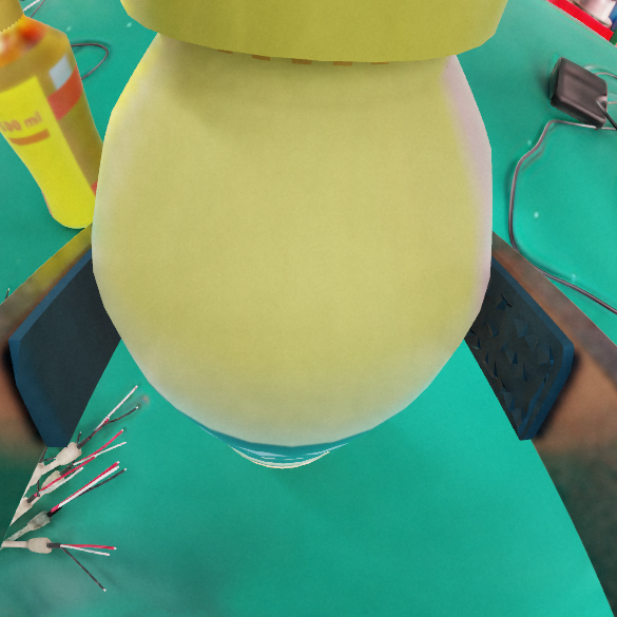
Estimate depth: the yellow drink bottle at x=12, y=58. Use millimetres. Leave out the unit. 162
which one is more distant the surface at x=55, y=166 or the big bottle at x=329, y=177 surface at x=55, y=166
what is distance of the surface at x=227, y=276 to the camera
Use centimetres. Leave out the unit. 3.6
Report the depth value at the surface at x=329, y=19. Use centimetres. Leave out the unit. 1.9
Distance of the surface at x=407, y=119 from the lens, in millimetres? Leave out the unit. 31
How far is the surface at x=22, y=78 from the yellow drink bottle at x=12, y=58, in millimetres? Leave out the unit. 15
